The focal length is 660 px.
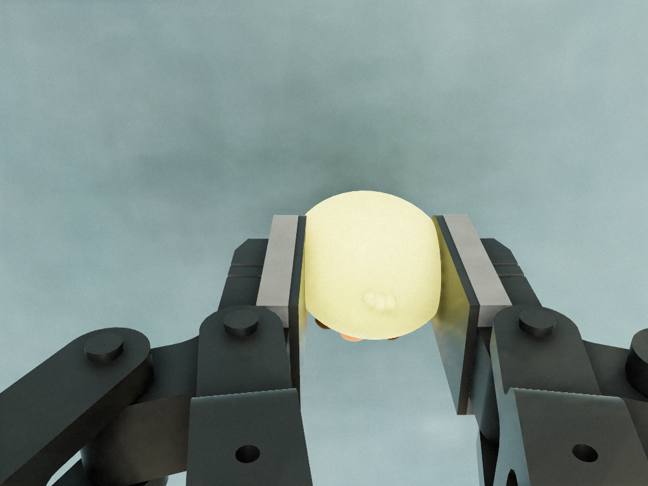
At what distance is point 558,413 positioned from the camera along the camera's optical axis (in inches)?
2.84

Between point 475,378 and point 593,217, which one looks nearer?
point 475,378

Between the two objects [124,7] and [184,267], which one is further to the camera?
[184,267]

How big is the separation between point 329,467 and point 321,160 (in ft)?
0.350

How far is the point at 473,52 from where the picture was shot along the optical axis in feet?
0.520

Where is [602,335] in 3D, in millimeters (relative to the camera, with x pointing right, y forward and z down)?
(83, 197, 27)

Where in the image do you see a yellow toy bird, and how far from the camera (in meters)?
(357, 279), 0.120 meters

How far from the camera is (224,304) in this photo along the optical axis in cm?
11.0

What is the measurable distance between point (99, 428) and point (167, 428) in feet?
0.037

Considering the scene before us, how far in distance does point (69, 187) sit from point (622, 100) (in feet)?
0.466

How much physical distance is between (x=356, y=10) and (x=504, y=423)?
0.106 m

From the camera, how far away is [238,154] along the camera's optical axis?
16.9cm

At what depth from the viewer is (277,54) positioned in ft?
0.517

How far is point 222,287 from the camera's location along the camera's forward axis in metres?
0.186

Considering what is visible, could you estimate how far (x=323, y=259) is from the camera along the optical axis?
123 mm

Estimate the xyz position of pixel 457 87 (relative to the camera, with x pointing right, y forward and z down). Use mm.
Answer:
(33, 162, -38)

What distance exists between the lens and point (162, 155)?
16.8 cm
